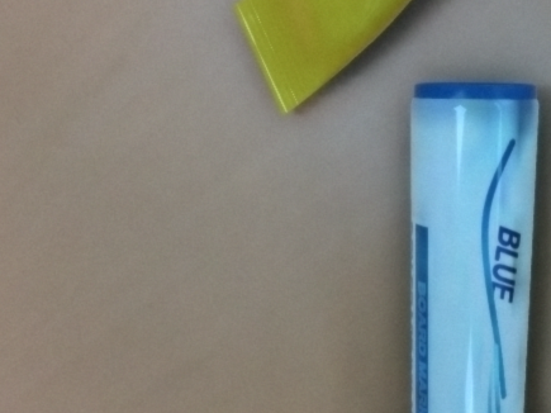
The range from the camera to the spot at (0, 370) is 0.155 meters.
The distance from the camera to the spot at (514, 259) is 0.082 meters.
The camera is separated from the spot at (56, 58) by 0.131 meters.
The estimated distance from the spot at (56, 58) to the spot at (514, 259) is 0.094 meters.
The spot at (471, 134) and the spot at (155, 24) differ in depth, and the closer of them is the spot at (471, 134).
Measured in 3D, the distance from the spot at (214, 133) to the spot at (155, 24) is 0.022 meters.
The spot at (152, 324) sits 0.133 meters from the camera.
